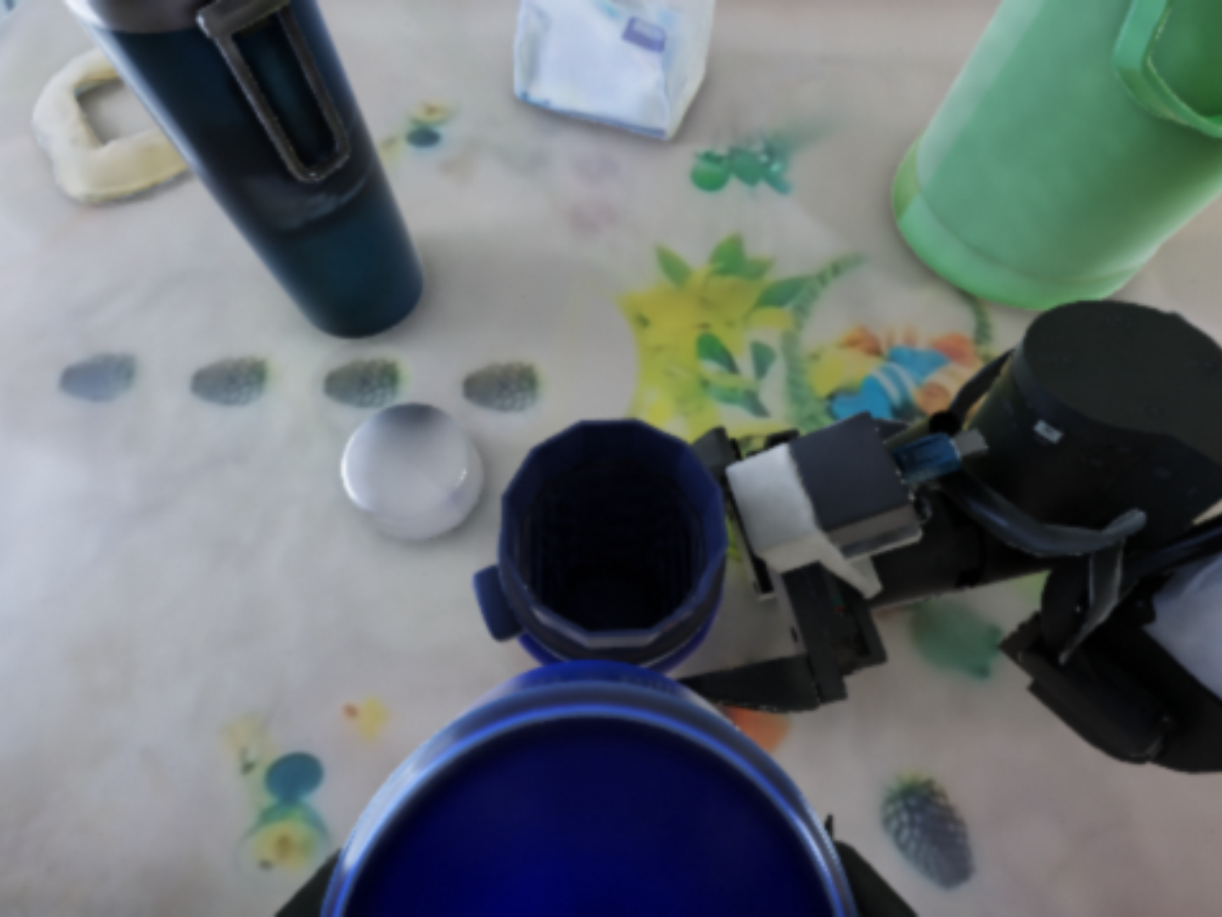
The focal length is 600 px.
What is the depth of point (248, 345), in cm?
38.3
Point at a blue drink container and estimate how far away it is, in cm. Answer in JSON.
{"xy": [637, 526], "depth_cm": 23.3}
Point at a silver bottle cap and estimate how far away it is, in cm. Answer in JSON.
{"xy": [421, 464], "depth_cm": 31.3}
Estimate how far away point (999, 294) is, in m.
0.386
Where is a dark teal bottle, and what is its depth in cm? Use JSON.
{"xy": [332, 230], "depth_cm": 30.5}
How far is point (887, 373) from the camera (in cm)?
37.4
